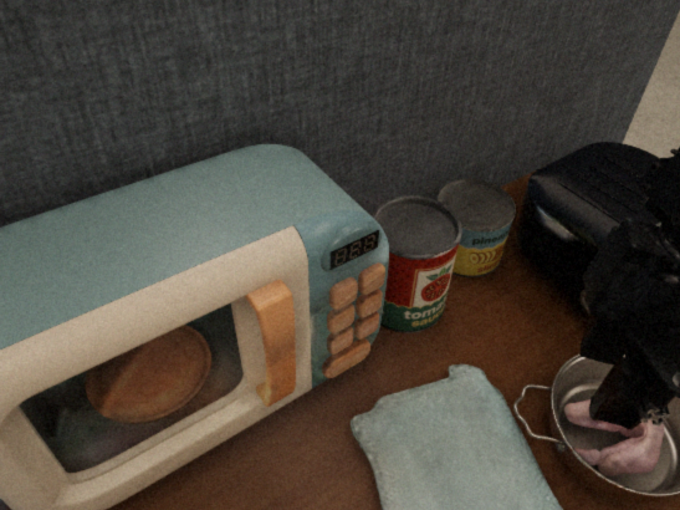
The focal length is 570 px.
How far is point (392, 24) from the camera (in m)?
0.38
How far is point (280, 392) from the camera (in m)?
0.34
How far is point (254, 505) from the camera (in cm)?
33.8
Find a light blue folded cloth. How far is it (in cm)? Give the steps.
Pixel: (422, 443)
Opposite edges: (381, 505), (525, 440)
Size in pixels = √((525 - 381)² + (505 - 440)²) = 158 px
Real size ≈ 10.3 cm
Distance = focal length × real size / size in pixels = 570 × 10.3 / 158 = 37.2 cm
